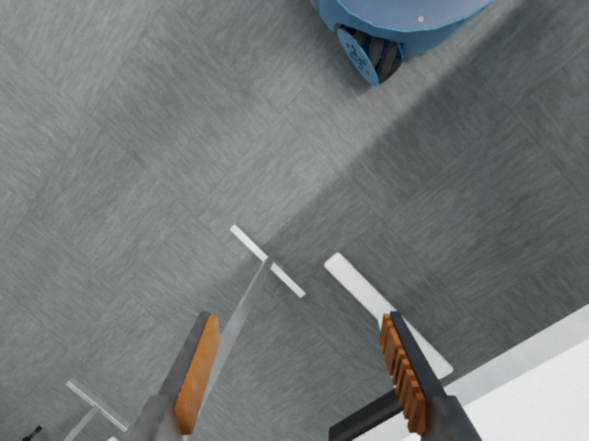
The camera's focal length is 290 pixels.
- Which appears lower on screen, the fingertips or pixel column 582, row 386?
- Pixel column 582, row 386.
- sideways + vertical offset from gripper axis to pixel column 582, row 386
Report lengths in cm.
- 21.8cm to the right, 11.5cm down.
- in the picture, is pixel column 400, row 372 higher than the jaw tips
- No.
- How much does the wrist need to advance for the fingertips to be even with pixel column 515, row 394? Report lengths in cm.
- 6.0cm.
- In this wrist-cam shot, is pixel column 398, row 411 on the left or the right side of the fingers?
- Right.
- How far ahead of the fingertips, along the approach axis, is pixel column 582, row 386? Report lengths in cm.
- 5.6cm.
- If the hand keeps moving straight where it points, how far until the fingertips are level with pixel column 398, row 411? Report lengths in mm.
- 87mm.
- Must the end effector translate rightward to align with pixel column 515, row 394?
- Yes.
